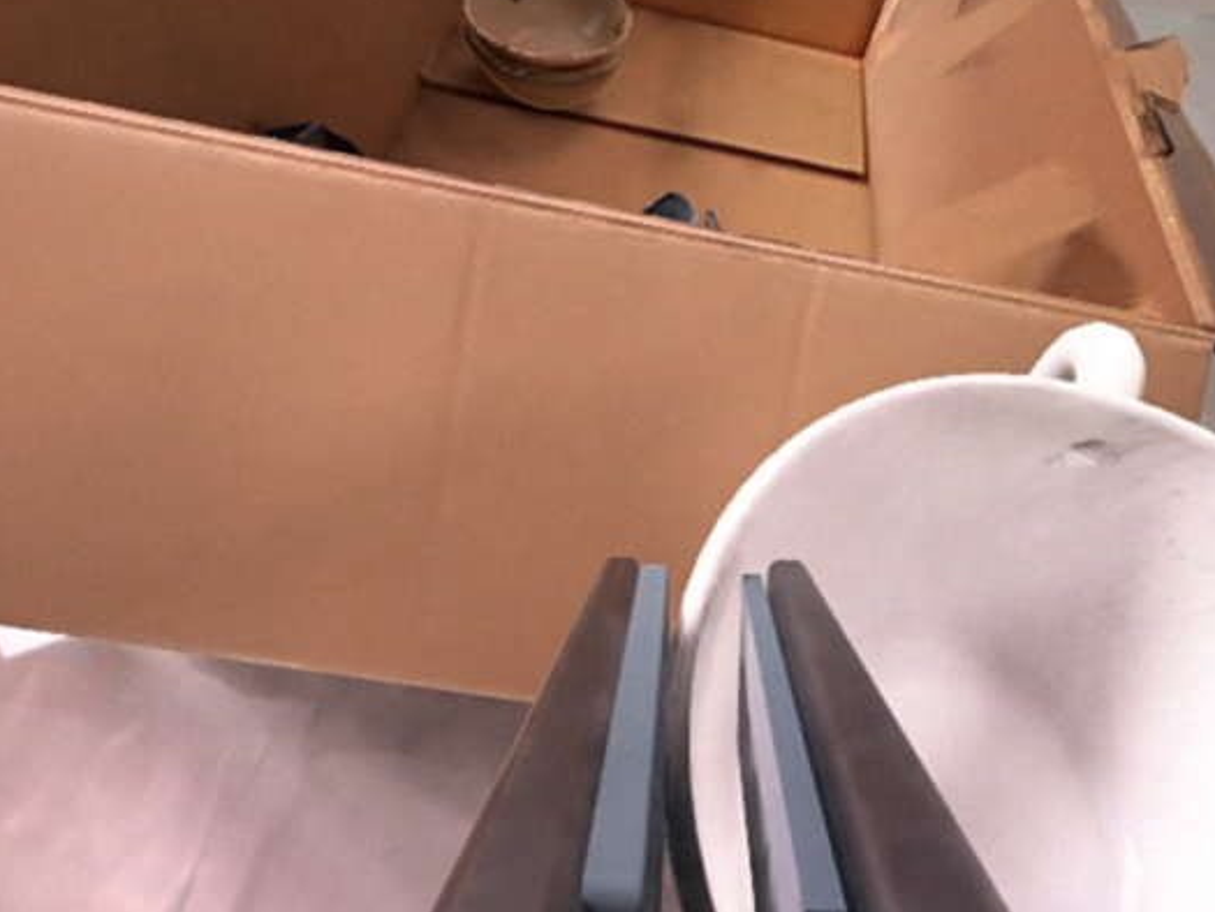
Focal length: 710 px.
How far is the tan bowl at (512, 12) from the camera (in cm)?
56.0
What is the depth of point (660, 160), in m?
0.598
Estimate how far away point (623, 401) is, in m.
0.211
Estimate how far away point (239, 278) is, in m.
0.203
